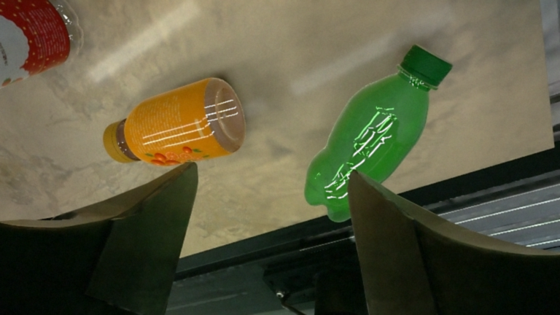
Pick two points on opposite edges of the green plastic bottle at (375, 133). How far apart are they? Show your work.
Actual size ≈ 11.9 cm
Opposite edges: (326, 207), (417, 70)
Size in the image = √((417 - 326)² + (207 - 70)²) = 164 px
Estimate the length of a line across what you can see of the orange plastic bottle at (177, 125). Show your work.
Actual size ≈ 11.4 cm
Opposite edges: (113, 142), (242, 110)
Size in the image = √((242 - 113)² + (142 - 110)²) = 133 px
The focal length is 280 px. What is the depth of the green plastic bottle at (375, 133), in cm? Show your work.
Distance from the camera = focal length × actual size / size in the image = 280 × 11.9 / 164 = 20.3 cm
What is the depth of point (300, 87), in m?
0.246
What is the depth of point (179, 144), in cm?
21.8
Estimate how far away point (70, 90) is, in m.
0.280
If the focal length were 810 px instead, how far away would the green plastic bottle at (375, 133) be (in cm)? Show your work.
Distance from the camera = focal length × actual size / size in the image = 810 × 11.9 / 164 = 58.8 cm
